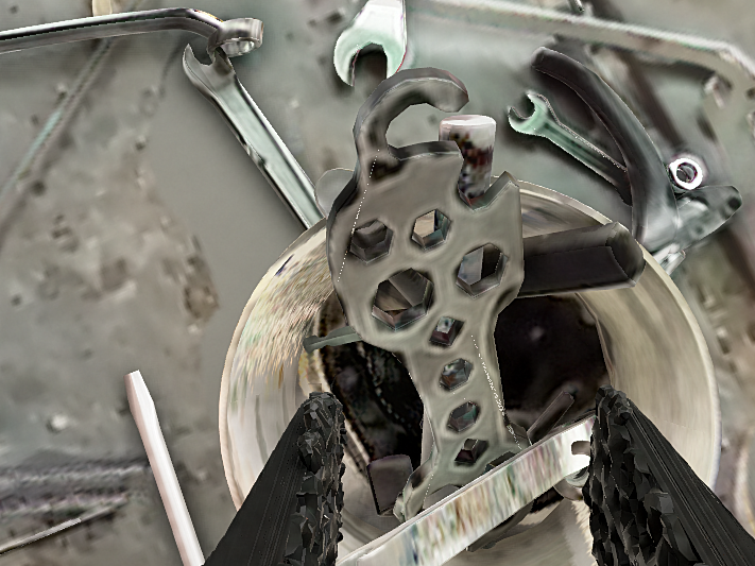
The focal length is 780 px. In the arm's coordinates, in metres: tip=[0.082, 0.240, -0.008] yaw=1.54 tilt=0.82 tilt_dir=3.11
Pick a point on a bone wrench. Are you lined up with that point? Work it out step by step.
Bone wrench: at (391, 171)
Where the gripper would land if lowered vertically: (439, 384)
Offset right in the picture ≈ -0.011 m
Offset up in the picture ≈ 0.048 m
Picture right, in the arm's axes = (cos(yaw), sin(yaw)) = (cos(1.54), sin(1.54)) = (0.031, 1.000)
Picture up, in the arm's axes = (-sin(yaw), cos(yaw)) = (-1.000, 0.031)
Move = offset right × picture right + offset up × picture up = -0.011 × (0.031, 1.000) + 0.048 × (-1.000, 0.031) = (-0.048, -0.010) m
Target = tip + move = (0.082, 0.240) + (-0.048, -0.010) = (0.034, 0.230) m
Distance to move = √((-0.048)² + (-0.010)²) = 0.049 m
Lined up (within 0.02 m)? 0.049 ≥ 0.02, so no
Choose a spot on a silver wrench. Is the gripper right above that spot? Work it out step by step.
Silver wrench: at (435, 544)
Where the gripper would land if lowered vertically: (439, 384)
Offset right in the picture ≈ -0.001 m
Offset up in the picture ≈ -0.040 m
Picture right, in the arm's axes = (cos(yaw), sin(yaw)) = (cos(1.54), sin(1.54)) = (0.031, 1.000)
Picture up, in the arm's axes = (-sin(yaw), cos(yaw)) = (-1.000, 0.031)
Move = offset right × picture right + offset up × picture up = -0.001 × (0.031, 1.000) + (-0.040) × (-1.000, 0.031) = (0.040, -0.002) m
Target = tip + move = (0.082, 0.240) + (0.040, -0.002) = (0.122, 0.238) m
Distance to move = √(0.040² + (-0.002)²) = 0.040 m
Lined up (within 0.02 m)? 0.040 ≥ 0.02, so no
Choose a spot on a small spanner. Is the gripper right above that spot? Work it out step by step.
Small spanner: at (564, 135)
Where the gripper would land if lowered vertically: (439, 384)
Offset right in the picture ≈ 0.061 m
Offset up in the picture ≈ 0.101 m
Picture right, in the arm's axes = (cos(yaw), sin(yaw)) = (cos(1.54), sin(1.54)) = (0.031, 1.000)
Picture up, in the arm's axes = (-sin(yaw), cos(yaw)) = (-1.000, 0.031)
Move = offset right × picture right + offset up × picture up = 0.061 × (0.031, 1.000) + 0.101 × (-1.000, 0.031) = (-0.099, 0.064) m
Target = tip + move = (0.082, 0.240) + (-0.099, 0.064) = (-0.017, 0.304) m
Distance to move = √((-0.099)² + 0.064²) = 0.118 m
Lined up (within 0.02 m)? 0.118 ≥ 0.02, so no
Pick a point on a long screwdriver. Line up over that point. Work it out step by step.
Long screwdriver: at (185, 529)
Where the gripper would land if lowered vertically: (439, 384)
Offset right in the picture ≈ -0.102 m
Offset up in the picture ≈ -0.067 m
Picture right, in the arm's axes = (cos(yaw), sin(yaw)) = (cos(1.54), sin(1.54)) = (0.031, 1.000)
Picture up, in the arm's axes = (-sin(yaw), cos(yaw)) = (-1.000, 0.031)
Move = offset right × picture right + offset up × picture up = -0.102 × (0.031, 1.000) + (-0.067) × (-1.000, 0.031) = (0.064, -0.104) m
Target = tip + move = (0.082, 0.240) + (0.064, -0.104) = (0.146, 0.136) m
Distance to move = √(0.064² + (-0.104)²) = 0.122 m
Lined up before moving (within 0.02 m)? 0.122 ≥ 0.02, so no
